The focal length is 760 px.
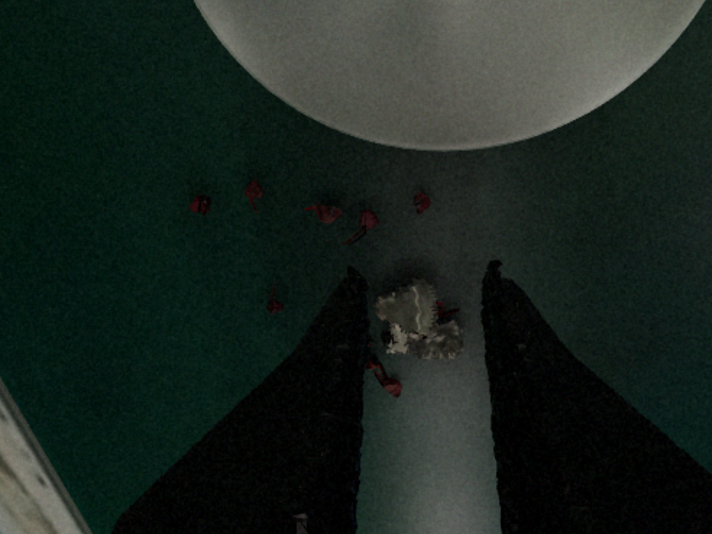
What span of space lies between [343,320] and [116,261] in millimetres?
141

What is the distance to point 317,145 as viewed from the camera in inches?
8.50

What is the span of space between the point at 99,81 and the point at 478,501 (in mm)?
234

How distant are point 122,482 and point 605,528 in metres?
0.29

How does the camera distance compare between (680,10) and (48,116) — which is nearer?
(680,10)

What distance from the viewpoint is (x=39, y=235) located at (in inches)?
9.59

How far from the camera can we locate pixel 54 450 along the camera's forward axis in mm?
321

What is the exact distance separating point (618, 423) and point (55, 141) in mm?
179

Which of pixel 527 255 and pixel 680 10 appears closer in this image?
pixel 680 10

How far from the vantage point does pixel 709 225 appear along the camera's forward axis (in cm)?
22.8

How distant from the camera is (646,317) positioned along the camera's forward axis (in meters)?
0.26

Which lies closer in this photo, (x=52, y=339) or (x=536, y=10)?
(x=536, y=10)

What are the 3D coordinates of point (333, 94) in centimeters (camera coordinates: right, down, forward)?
(-0.4, -3.2, 13.8)

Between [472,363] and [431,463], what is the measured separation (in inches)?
2.50

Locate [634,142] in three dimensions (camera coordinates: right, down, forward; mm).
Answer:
(79, -35, 210)

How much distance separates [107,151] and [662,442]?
0.577 ft

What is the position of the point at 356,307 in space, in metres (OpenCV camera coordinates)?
(0.000, 0.007, 0.135)

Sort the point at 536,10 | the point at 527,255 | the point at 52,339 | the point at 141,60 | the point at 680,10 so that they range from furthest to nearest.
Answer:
the point at 52,339, the point at 527,255, the point at 141,60, the point at 536,10, the point at 680,10

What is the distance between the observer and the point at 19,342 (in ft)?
0.91

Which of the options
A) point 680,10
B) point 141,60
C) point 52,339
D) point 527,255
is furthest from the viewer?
point 52,339

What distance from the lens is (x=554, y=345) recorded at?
0.12 metres

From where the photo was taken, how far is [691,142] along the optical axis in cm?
20.9

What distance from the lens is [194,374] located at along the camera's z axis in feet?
0.94
